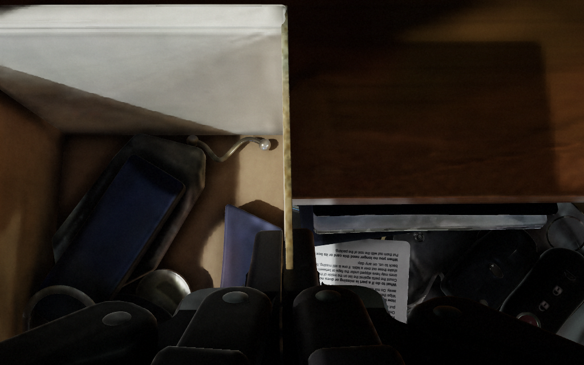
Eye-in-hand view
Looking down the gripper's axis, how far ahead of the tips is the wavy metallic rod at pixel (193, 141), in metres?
approx. 0.06 m
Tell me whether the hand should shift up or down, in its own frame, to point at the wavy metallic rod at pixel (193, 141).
up
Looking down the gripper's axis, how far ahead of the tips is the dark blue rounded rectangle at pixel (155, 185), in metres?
approx. 0.05 m
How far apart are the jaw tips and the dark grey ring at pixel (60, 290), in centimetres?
approx. 7 cm
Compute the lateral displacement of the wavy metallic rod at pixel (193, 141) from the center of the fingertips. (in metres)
0.03 m to the left
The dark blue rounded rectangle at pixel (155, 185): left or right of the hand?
left
